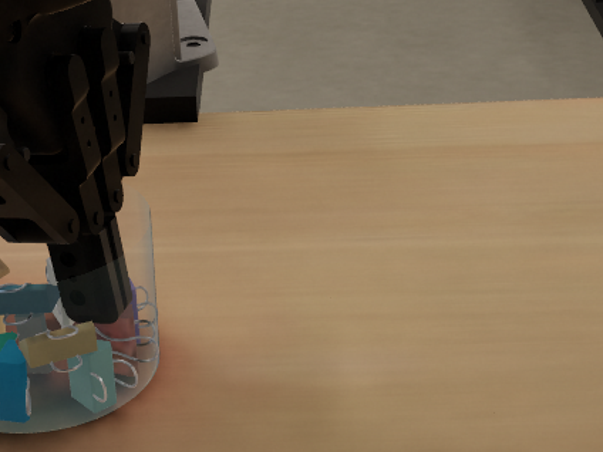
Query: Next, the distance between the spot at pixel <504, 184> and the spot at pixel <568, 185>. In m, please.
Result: 0.029 m
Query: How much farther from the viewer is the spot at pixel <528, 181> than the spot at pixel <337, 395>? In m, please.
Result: 0.152 m
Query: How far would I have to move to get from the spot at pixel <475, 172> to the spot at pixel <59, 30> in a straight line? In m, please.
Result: 0.277 m
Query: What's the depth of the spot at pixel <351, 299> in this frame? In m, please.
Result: 0.621 m
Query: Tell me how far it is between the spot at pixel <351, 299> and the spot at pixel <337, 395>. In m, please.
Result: 0.070 m
